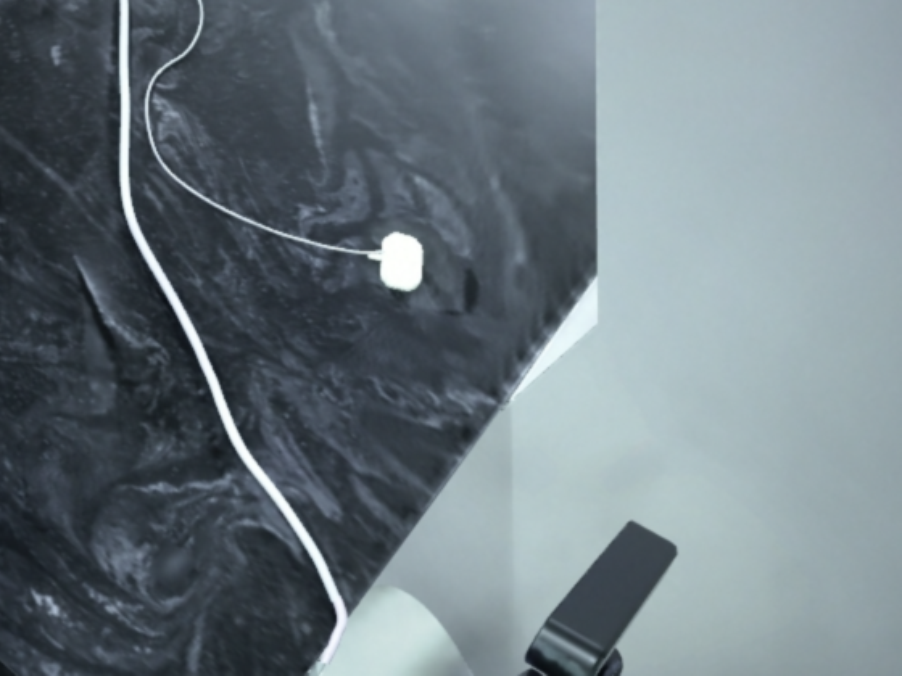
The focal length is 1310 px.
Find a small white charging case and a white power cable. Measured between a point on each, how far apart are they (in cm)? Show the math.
Small white charging case: at (400, 251), depth ≈ 124.6 cm
White power cable: at (179, 313), depth ≈ 115.5 cm
Difference across the image ≈ 21.1 cm
Depth difference = 124.6 − 115.5 = 9.1 cm
Total distance = √(difference across the image² + depth difference²) = √(21.1² + 9.1²) = 23.0 cm
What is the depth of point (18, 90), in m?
1.228
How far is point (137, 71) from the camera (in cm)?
128.1
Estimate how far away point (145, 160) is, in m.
1.235
